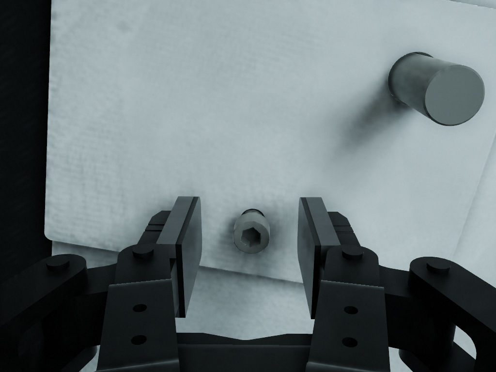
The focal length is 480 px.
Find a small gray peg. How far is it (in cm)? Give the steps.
Location: (257, 236)
Edges: (233, 231), (269, 231)
Size in the image = 269 - 233 = 36 px
Real size ≈ 1.2 cm
Distance = focal length × real size / size in the image = 480 × 1.2 / 36 = 16.0 cm
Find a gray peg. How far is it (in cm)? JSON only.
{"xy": [449, 83], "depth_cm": 12.2}
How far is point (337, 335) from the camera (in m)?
0.08
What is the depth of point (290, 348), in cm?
8.5
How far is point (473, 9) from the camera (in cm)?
14.9
